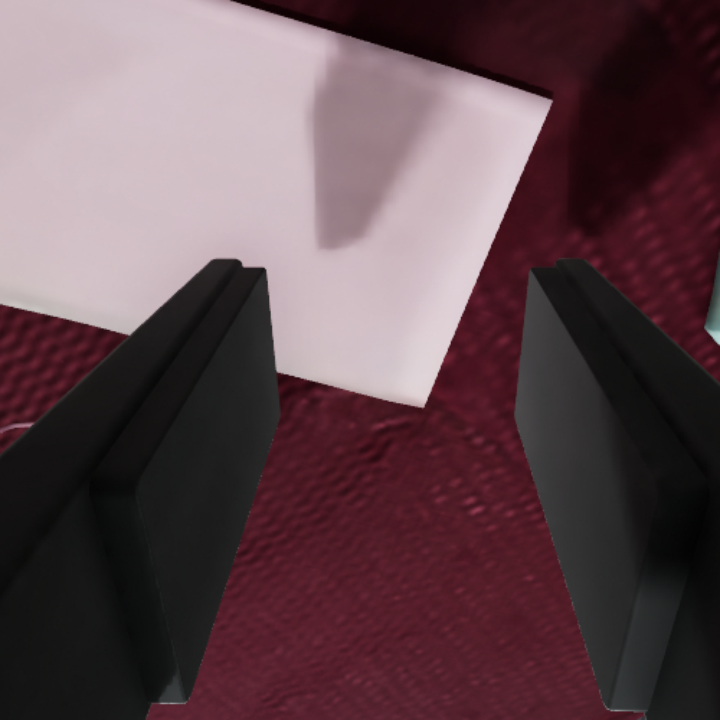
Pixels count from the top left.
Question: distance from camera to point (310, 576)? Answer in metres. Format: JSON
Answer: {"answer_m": 0.144}

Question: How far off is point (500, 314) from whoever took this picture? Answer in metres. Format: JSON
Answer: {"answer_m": 0.107}

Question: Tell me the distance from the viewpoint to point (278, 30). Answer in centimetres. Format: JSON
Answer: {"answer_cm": 8.4}

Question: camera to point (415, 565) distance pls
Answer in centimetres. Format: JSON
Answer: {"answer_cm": 14.0}

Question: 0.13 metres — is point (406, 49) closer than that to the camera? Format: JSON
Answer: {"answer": true}

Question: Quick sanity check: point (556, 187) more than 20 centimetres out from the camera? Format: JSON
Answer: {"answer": false}

